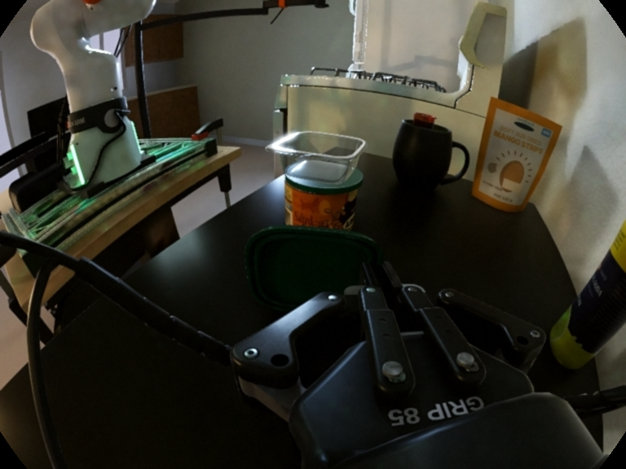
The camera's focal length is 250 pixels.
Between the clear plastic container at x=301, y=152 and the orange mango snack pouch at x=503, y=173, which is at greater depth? The orange mango snack pouch, I'd say.
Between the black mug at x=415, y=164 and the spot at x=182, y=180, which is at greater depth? The spot at x=182, y=180, I'd say.
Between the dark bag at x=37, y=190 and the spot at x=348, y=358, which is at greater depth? The dark bag at x=37, y=190, I'd say.
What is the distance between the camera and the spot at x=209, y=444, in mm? Around 110 mm.
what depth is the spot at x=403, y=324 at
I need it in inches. 4.6 in, roughly.
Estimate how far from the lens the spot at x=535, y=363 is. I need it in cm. I'd estimate 14.4 cm.
